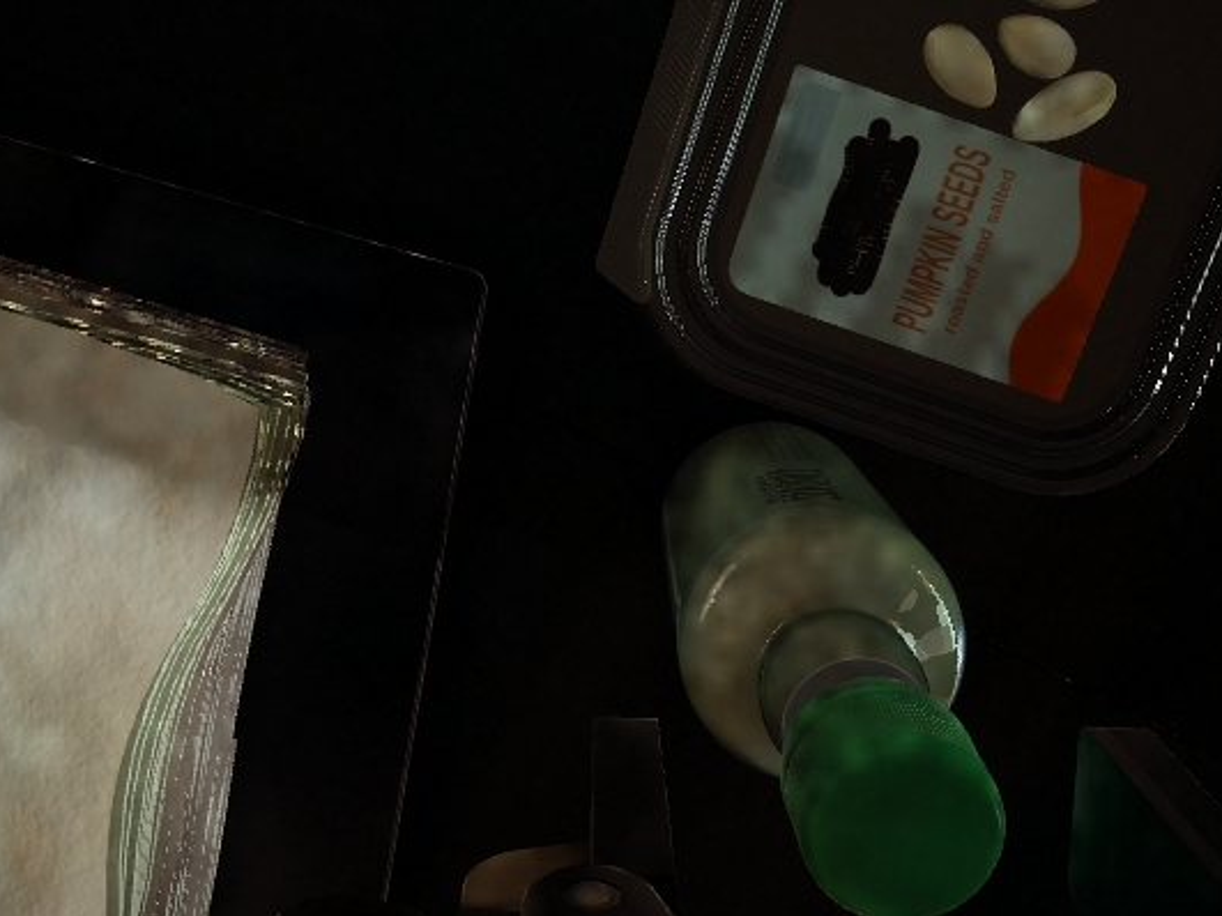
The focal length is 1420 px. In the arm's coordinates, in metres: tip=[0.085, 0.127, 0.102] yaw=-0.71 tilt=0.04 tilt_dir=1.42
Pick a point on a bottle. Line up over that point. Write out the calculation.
Bottle: at (774, 500)
Going straight down, the gripper lands at: (846, 770)
Error right in the image: about -0.001 m
Error up in the image: about 0.015 m
Image right, in the arm's axes = (cos(yaw), sin(yaw)) = (cos(-0.71), sin(-0.71)) = (0.758, -0.652)
Image up, in the arm's axes = (-sin(yaw), cos(yaw)) = (0.652, 0.758)
Move = error right * image right + error up * image up = -0.001 * (0.758, -0.652) + 0.015 * (0.652, 0.758) = (0.009, 0.012) m
Target = tip + move = (0.085, 0.127) + (0.009, 0.012) = (0.094, 0.139) m
Length of the move = sqrt(0.009^2 + 0.012^2) = 0.015 m
Lined up already (within 0.02 m)? 0.015 < 0.02, so yes
